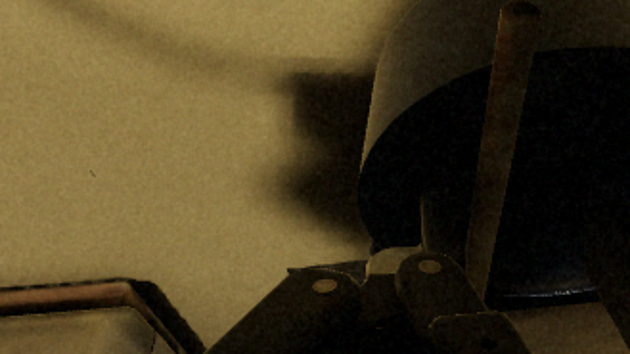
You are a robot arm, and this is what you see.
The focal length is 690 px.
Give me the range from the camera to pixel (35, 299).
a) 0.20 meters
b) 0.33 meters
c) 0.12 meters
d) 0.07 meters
b)
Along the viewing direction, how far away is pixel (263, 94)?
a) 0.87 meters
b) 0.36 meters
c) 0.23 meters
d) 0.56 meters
c)
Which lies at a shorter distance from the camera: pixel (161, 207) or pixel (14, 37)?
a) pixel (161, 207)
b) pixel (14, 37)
b)
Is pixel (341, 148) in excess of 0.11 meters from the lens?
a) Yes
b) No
a)
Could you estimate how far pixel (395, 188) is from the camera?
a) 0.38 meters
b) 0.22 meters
b)
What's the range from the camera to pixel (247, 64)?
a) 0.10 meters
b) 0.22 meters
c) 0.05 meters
b)
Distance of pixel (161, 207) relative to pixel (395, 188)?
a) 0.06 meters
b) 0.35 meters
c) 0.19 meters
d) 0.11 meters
d)
